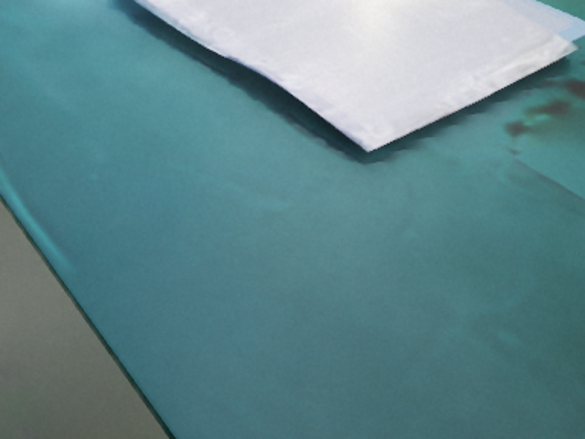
Operator: Give an estimate of the distance between the spot at pixel (92, 223) and the spot at pixel (203, 307). In centimetres, please.
Robot: around 5.7 centimetres
Operator: Is the spot at pixel (92, 223) in front of the spot at pixel (374, 346), as seen from the camera? (Y/N)
Robot: N
Operator: The spot at pixel (459, 383) or the spot at pixel (255, 258), which one's closer?
Robot: the spot at pixel (459, 383)
Operator: Camera-to-spot at pixel (203, 307) range, in centimetres?
Robot: around 26.9 centimetres
Operator: How far is the spot at pixel (489, 404) from me, looking through this camera, in centimetres?
Robot: around 24.0 centimetres
